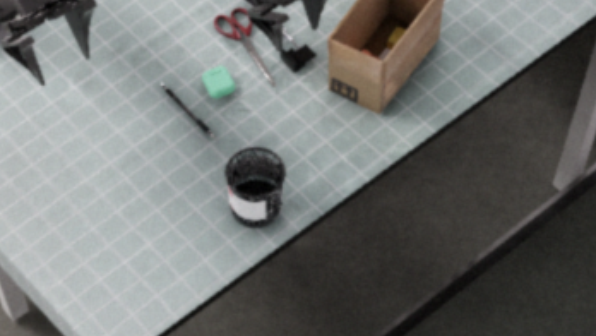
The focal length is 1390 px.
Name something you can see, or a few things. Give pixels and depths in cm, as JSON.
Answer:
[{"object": "red handled scissors", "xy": [257, 62], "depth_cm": 227.9}, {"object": "brown cardboard box", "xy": [411, 12], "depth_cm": 229.7}, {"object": "black mesh pen holder", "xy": [254, 204], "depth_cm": 205.0}]

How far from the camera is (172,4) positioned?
2350mm

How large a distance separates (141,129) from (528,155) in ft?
3.803

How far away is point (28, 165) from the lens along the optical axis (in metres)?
2.172

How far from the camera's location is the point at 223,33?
2.306 m

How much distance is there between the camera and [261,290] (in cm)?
290.1

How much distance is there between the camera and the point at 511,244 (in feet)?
9.592

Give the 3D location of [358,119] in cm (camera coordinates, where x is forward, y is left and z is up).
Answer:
(222.3, -9.6, 7.7)

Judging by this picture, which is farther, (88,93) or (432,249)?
(432,249)

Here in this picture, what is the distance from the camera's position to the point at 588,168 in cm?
307.1

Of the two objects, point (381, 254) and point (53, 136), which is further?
point (381, 254)

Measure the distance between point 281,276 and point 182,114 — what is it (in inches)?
30.47

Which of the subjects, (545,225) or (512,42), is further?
(545,225)

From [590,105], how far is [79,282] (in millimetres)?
1176

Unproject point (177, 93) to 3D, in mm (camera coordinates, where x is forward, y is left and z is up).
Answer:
(2250, 195, 120)

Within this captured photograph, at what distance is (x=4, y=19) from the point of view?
2322mm

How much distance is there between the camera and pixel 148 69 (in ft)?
7.467

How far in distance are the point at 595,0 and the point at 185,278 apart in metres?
0.849
